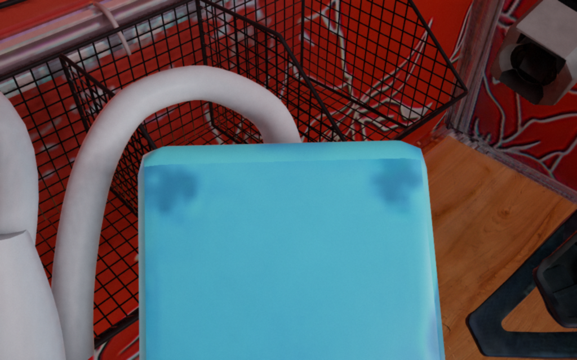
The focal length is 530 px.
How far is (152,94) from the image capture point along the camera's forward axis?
0.361 feet

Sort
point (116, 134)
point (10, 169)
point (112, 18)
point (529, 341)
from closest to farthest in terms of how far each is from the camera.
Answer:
point (10, 169) → point (116, 134) → point (529, 341) → point (112, 18)

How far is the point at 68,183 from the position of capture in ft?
0.324

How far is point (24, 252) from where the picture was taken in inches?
2.76

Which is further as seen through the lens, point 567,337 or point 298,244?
point 567,337

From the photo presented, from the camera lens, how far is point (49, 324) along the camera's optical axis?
7.2 cm

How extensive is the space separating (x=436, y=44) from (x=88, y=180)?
32.2 cm

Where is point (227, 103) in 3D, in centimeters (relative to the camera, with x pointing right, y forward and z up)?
(-1.3, 11.3, 1.7)

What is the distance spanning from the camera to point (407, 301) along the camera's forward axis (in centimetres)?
8.2

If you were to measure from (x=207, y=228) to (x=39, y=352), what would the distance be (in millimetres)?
28

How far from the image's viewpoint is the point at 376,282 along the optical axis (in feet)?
0.271

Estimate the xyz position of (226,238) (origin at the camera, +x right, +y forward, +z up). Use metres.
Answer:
(-0.010, 0.083, -0.009)

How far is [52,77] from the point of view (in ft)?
1.074

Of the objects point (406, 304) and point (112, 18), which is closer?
point (406, 304)

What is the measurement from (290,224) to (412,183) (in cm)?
2.1

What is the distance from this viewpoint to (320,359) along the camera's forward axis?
0.081 meters
